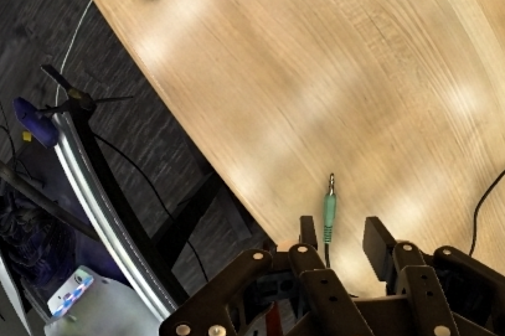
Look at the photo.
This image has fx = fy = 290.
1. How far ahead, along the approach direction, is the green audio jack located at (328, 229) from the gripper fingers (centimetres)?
3.0 centimetres.
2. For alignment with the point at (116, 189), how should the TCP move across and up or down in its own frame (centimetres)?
Left 25.0 centimetres, down 2.7 centimetres.
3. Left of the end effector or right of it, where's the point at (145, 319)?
Left.
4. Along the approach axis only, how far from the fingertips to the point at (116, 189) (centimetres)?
16.2 centimetres.
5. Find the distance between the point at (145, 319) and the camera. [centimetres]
31.7 centimetres.
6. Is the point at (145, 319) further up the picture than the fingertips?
No.
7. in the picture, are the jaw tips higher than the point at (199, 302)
Yes.
